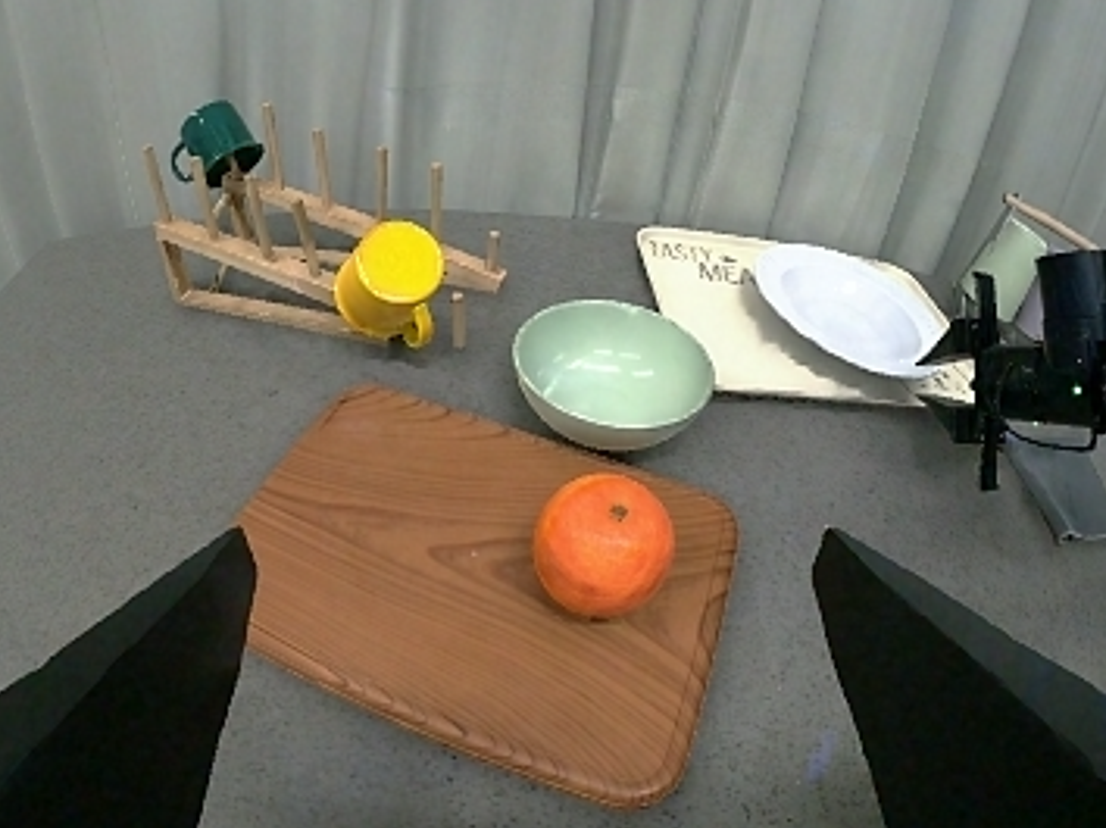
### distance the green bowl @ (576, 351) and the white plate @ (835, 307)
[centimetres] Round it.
about 32 cm

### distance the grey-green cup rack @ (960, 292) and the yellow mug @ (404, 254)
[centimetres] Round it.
about 70 cm

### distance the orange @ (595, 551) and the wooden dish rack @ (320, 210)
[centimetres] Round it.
about 45 cm

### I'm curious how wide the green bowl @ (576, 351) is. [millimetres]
about 144 mm

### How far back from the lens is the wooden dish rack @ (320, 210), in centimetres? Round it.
about 53 cm

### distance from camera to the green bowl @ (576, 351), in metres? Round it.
about 0.47 m

